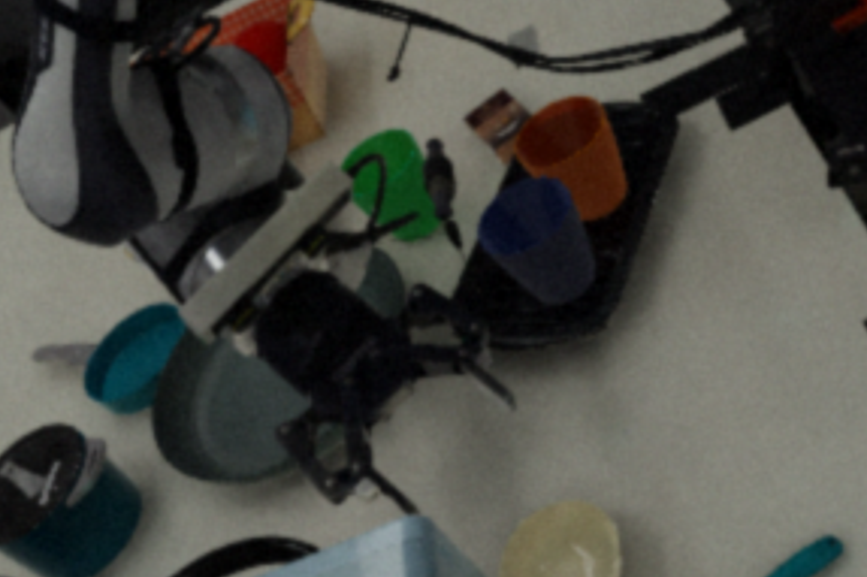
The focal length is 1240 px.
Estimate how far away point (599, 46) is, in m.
1.173
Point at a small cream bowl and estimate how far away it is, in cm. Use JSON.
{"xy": [545, 557], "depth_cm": 81.3}
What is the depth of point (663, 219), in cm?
98.3
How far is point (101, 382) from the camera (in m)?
1.182
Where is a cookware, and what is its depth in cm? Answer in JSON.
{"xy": [25, 481], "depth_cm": 98.0}
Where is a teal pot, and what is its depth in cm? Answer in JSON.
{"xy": [55, 557], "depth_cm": 98.5}
